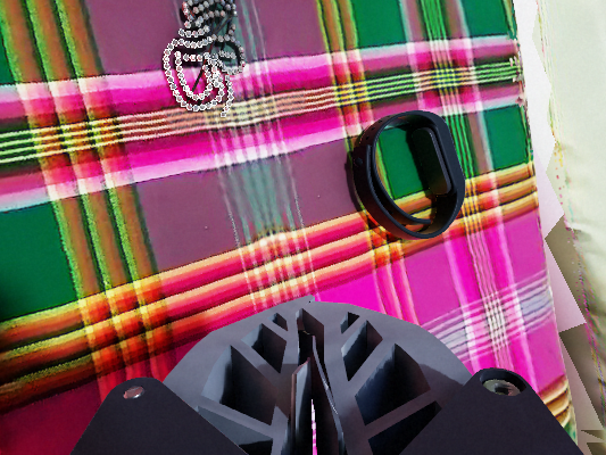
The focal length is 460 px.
Operator: Say how far the spot at (446, 133) is from the beaded hairpin located at (212, 38).
[a] 12 cm [b] 7 cm
Robot: a
Operator: Which is the far one, the beaded hairpin located at (212, 38) or the black wristband located at (442, 185)?
[a] the black wristband [b] the beaded hairpin
Robot: a
Operator: Is the spot at (382, 429) further back in the scene than the spot at (239, 334)?
[a] Yes [b] No
Robot: b
Operator: What depth does the camera see the spot at (446, 133) at?
[a] 23 cm [b] 15 cm [c] 9 cm
Robot: a
Operator: From the camera's point of view, which is nearer: the spot at (121, 432) or the spot at (290, 323)?
[a] the spot at (290, 323) [b] the spot at (121, 432)
Robot: b
Operator: Can you tell how far the spot at (393, 342) is from the camera?
[a] 9 cm [b] 15 cm
Robot: a
